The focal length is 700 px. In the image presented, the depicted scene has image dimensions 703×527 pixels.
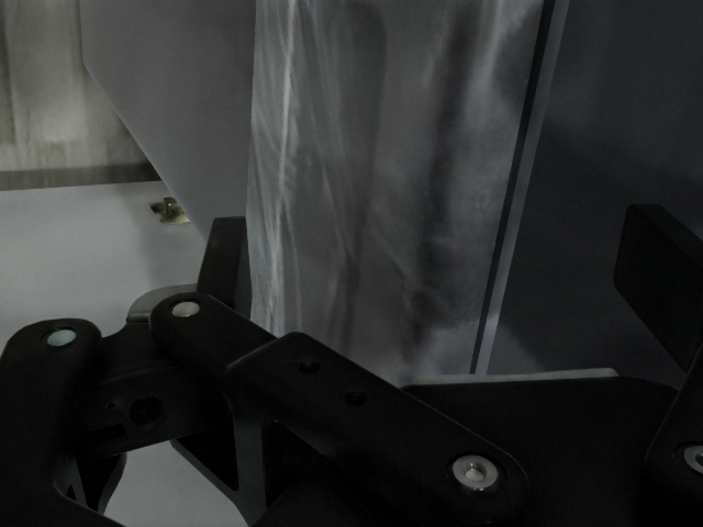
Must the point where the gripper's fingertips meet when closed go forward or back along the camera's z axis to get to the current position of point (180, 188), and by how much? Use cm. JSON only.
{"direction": "forward", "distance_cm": 24.0}

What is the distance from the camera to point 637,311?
157mm

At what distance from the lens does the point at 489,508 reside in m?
0.071

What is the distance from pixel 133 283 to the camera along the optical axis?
587 mm

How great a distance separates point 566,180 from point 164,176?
34.4cm

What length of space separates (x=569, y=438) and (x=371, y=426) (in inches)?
1.05

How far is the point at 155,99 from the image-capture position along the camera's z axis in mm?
445

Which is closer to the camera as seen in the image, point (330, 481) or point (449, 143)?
point (330, 481)

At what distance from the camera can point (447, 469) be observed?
0.252 feet

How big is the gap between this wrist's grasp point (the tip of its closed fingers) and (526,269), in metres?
0.287

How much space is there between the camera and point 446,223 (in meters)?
0.162

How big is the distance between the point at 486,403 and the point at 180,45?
332 millimetres

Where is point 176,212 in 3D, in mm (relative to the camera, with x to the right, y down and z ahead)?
(-181, -53, 724)

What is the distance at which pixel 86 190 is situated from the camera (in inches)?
30.16

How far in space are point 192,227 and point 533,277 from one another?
0.386 m

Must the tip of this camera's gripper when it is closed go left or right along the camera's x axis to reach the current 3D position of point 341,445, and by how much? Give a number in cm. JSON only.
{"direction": "left", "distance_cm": 2.0}

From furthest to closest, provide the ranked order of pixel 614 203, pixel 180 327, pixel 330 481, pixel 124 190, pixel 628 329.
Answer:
pixel 124 190, pixel 614 203, pixel 628 329, pixel 180 327, pixel 330 481

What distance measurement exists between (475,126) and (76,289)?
48.8 cm

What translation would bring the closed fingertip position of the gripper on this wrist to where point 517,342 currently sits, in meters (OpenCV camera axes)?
(0.068, 0.050, 0.195)

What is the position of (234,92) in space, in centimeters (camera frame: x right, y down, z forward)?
(-5.2, -7.5, 30.9)

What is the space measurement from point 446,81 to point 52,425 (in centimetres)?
10.2

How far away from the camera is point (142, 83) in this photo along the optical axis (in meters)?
0.474

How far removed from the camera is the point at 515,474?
0.247ft

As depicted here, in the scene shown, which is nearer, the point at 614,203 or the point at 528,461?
the point at 528,461

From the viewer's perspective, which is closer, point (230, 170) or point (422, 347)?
point (422, 347)

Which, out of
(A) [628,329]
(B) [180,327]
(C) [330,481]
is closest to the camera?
(C) [330,481]

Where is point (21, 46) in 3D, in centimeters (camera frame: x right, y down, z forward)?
(-36.7, -24.1, 77.7)
